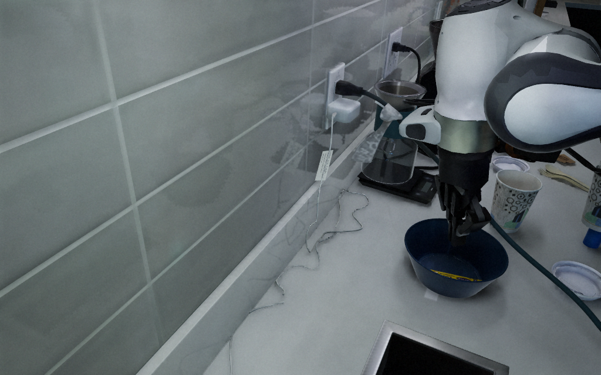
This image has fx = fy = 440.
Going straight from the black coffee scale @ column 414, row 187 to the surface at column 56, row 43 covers 86.4 centimetres.
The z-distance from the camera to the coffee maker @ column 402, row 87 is 100.3 centimetres.
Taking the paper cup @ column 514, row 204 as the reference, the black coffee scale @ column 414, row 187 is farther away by 16.5 centimetres.
